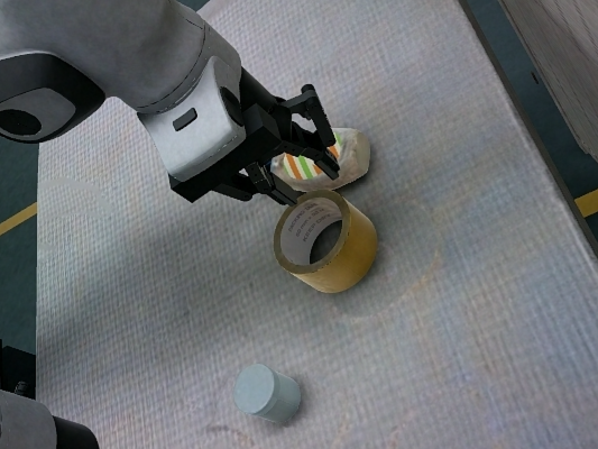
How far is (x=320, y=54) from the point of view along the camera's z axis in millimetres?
982

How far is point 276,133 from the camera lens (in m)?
0.589

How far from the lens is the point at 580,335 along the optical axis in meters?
0.652

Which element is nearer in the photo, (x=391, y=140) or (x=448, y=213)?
(x=448, y=213)

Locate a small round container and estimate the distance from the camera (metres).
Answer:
[291,403], 0.771 metres

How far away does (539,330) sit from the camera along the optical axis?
67.4 centimetres

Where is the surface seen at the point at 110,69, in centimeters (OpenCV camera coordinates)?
(-13.1, -10.8, 54.4)

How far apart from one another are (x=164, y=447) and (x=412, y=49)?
0.528 m

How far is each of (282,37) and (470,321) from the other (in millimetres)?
502

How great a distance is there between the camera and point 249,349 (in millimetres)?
850

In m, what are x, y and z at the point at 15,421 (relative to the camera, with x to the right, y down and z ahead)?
(-0.185, 0.128, 0.513)

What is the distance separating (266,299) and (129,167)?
35.8cm

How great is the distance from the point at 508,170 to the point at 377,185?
148 millimetres

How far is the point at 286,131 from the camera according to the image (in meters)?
0.677

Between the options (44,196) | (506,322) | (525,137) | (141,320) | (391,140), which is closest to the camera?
(506,322)

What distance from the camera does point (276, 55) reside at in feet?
3.377

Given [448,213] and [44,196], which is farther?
[44,196]

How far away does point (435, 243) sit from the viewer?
0.771 metres
